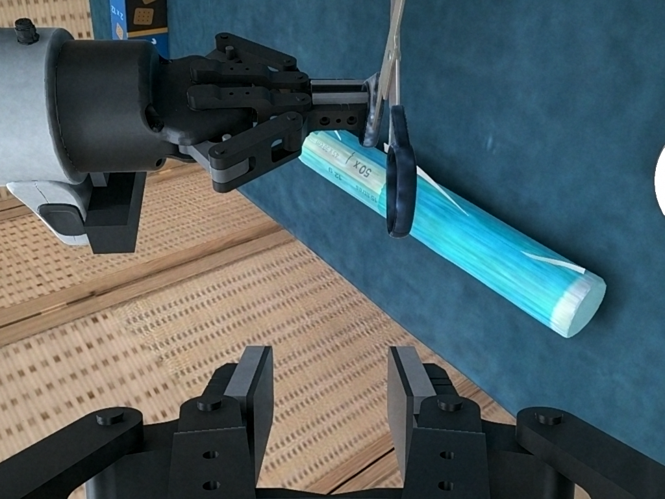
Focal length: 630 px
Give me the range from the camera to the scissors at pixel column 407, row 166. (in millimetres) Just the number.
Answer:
293
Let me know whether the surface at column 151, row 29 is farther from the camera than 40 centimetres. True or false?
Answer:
True.
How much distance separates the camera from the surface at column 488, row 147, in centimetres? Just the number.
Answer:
47.8
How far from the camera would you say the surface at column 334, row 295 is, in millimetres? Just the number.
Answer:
1351
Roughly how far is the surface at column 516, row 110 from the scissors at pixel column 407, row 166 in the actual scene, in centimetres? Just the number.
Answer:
19.2
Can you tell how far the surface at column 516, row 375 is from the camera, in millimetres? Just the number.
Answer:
532
